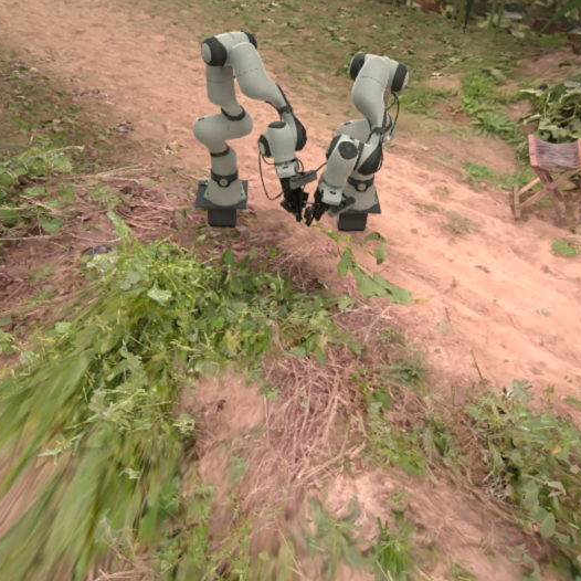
the point at 141,305-the point at 198,131 closer to camera:
the point at 141,305
camera range gap the point at 210,97 over the point at 151,315:
39 cm
the point at 221,324 z-depth:
211 cm
viewer distance to the point at 109,308:
210 cm
range to the point at 168,449:
192 cm
range the point at 210,97 to the point at 221,324:
95 cm
